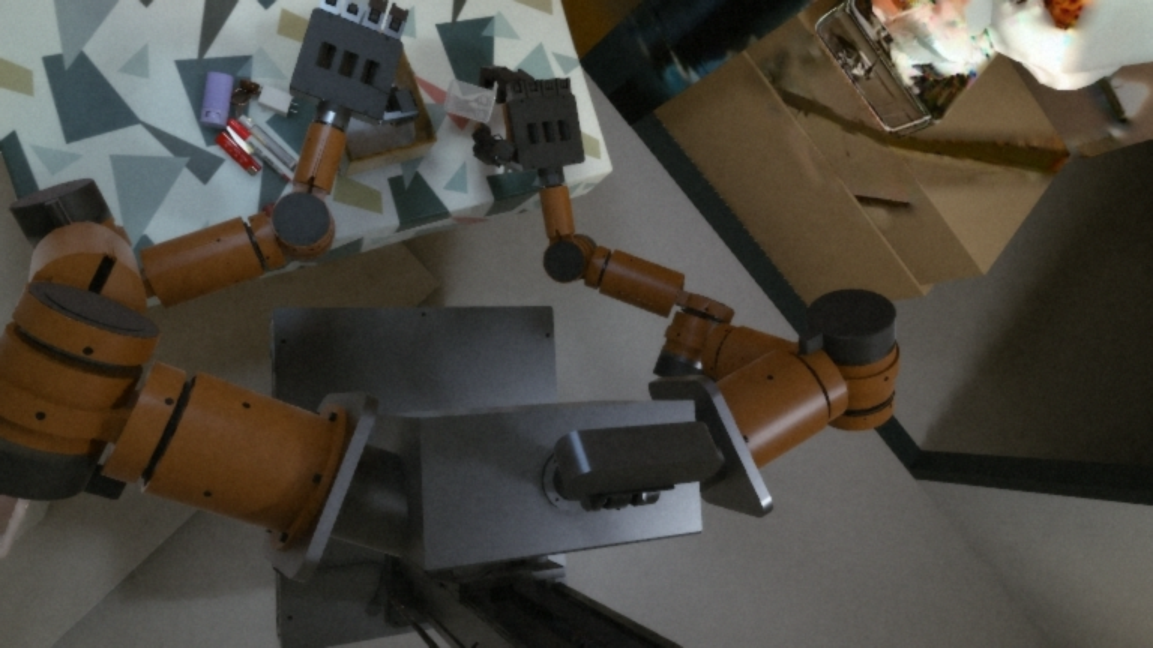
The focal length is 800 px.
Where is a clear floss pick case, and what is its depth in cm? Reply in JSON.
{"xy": [458, 104], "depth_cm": 140.2}
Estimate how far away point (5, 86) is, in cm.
119.6
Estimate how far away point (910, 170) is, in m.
1.769
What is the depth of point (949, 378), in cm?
260.5
